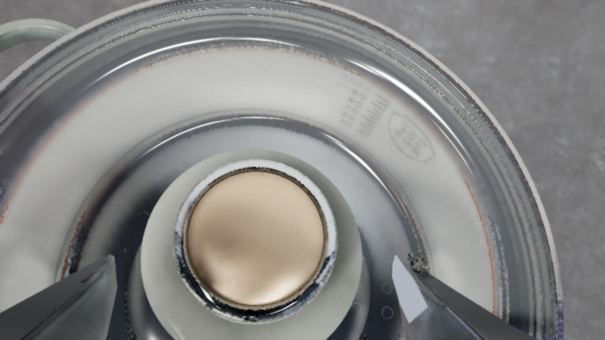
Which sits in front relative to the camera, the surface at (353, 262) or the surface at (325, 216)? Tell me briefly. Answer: The surface at (325, 216) is nearer.
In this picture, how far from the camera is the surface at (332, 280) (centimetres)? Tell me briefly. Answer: Somewhere near 16.1 cm.
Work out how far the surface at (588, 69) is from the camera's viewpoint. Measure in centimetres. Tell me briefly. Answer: Estimated at 39.4 cm.
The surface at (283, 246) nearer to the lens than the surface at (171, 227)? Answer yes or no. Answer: yes
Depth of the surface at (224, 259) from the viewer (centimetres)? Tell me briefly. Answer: About 13.3 cm.
